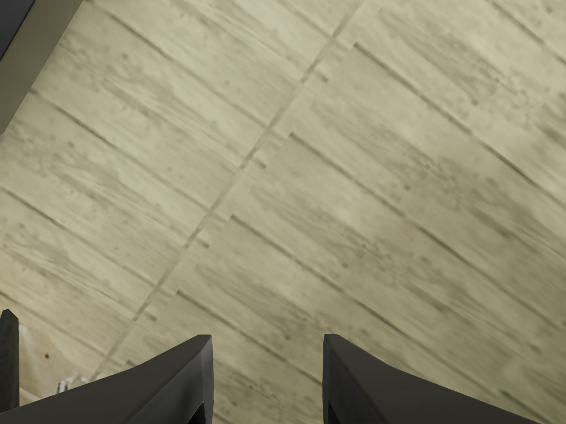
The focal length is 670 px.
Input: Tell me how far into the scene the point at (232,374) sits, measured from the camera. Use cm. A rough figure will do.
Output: In this image, the depth of the point at (232,374) is roughly 123 cm.
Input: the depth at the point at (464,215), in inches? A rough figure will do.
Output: From where the picture was taken, the point at (464,215) is about 44 in away.
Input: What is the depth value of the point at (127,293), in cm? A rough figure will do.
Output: The range from the camera to the point at (127,293) is 118 cm.
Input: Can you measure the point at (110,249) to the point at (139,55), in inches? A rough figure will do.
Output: The point at (139,55) lies at a distance from the point at (110,249) of about 13 in.
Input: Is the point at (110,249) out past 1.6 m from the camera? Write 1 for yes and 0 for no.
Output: 0
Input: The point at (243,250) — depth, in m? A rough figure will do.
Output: Seen from the camera, the point at (243,250) lies at a depth of 1.15 m.
